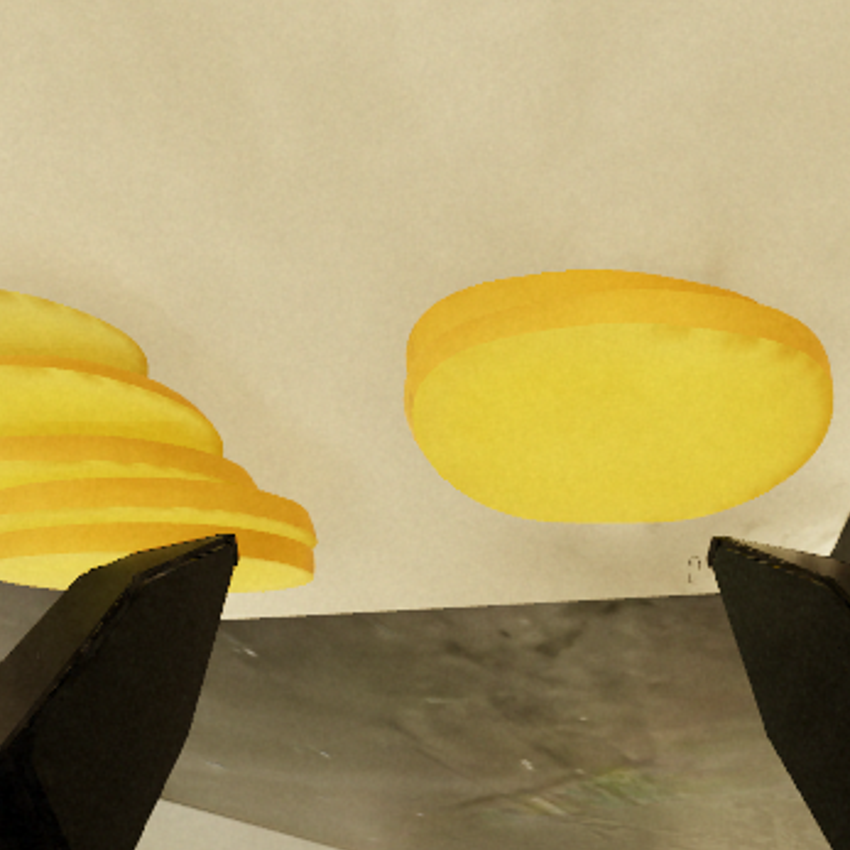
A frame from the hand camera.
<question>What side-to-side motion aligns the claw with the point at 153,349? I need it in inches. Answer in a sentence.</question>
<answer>The lateral shift required before the jaws line up with the point at 153,349 is 2.3 inches left.</answer>
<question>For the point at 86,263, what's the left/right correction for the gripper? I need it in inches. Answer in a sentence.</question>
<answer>To line the gripper up with the point at 86,263, it needs to move 2.4 inches left.</answer>
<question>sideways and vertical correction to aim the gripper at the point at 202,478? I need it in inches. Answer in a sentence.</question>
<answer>Before approaching the point at 202,478, the arm must first move 2.0 inches left and 0.3 inches up.</answer>
